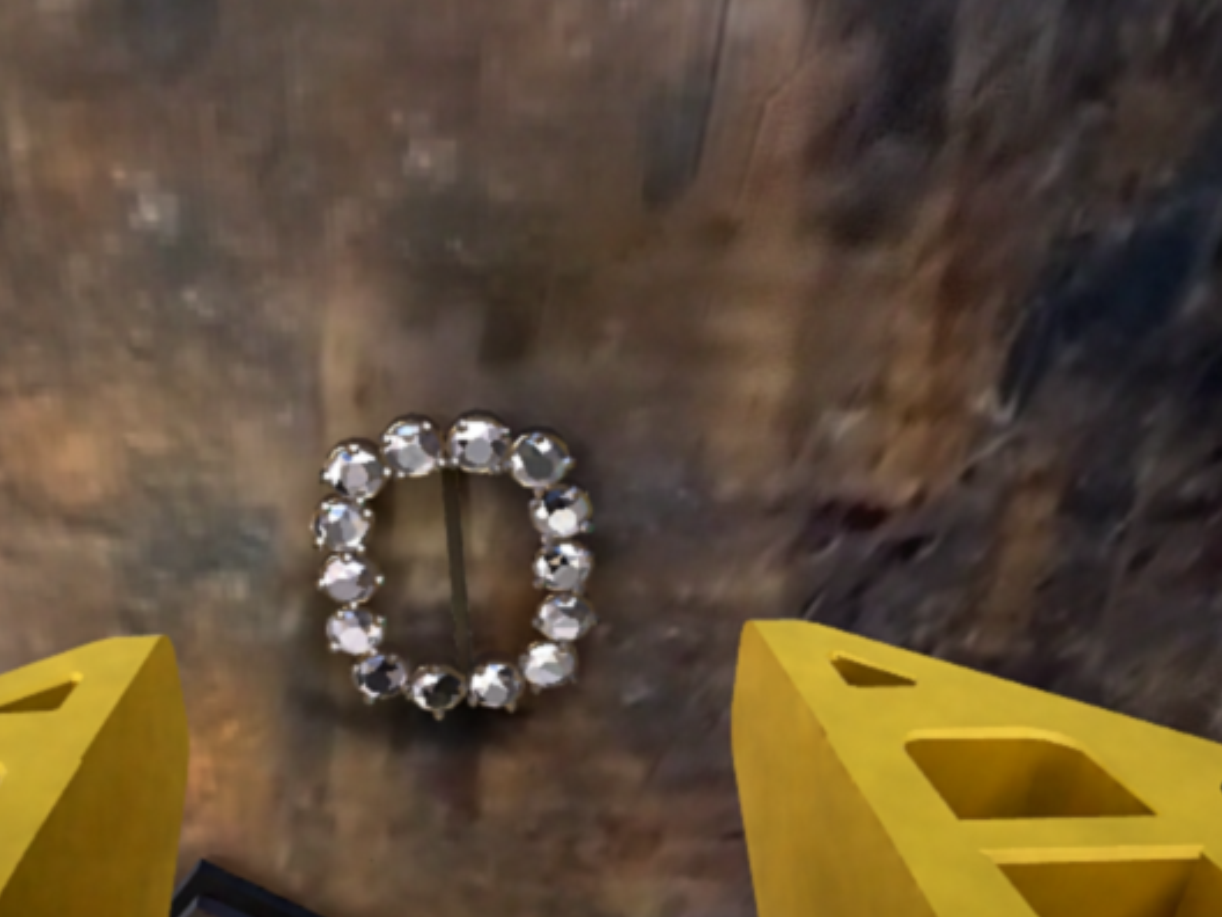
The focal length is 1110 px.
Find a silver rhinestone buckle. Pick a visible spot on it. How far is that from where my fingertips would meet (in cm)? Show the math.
Where the fingertips would meet: pixel (460, 665), depth ≈ 9.1 cm
Silver rhinestone buckle: pixel (406, 450), depth ≈ 9.5 cm
Forward = object depth - fingertip depth = 9.5 - 9.1 = 0.4 cm
Right of the fingertips ≈ -0.5 cm
Down from the fingertips ≈ -1.7 cm
Straight-line distance = √(forward² + right² + down²) = √(0.4² + (-0.5)² + (-1.7)²) = 1.8 cm
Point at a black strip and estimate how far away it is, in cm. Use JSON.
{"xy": [204, 876], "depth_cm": 11.5}
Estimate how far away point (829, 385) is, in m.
0.098
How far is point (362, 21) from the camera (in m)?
0.085
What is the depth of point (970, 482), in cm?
10.2
